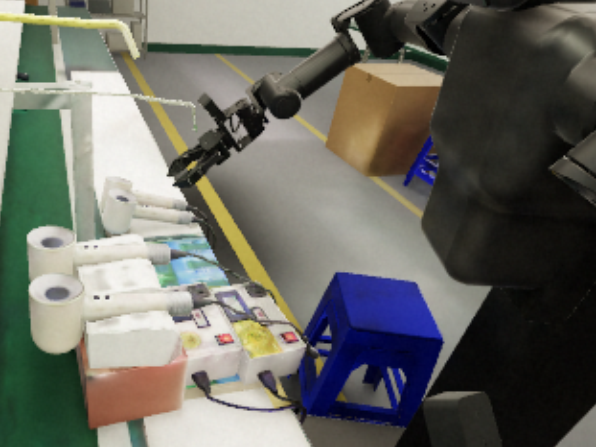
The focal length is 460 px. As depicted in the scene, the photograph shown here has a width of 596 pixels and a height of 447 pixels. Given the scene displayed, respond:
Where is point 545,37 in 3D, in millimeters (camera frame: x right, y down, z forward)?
(228, -182, 564)

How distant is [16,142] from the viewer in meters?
1.495

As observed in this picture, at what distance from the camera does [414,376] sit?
5.121 feet

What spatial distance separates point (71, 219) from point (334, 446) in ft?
3.309

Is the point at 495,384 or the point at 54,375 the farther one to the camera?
the point at 495,384

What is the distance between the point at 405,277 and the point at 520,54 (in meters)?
2.346

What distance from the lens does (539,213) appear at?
0.675 metres

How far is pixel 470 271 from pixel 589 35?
31.2 cm

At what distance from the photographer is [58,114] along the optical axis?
1.799m

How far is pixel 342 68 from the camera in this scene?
3.808 ft

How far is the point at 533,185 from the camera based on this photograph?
616mm

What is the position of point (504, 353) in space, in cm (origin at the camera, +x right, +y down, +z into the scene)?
(32.3, 23.2, 88.7)

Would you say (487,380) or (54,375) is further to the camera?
(487,380)

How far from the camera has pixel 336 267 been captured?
2780 mm

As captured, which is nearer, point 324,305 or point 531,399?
point 531,399

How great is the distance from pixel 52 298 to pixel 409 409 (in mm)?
1351

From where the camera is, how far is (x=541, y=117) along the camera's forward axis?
1.897ft
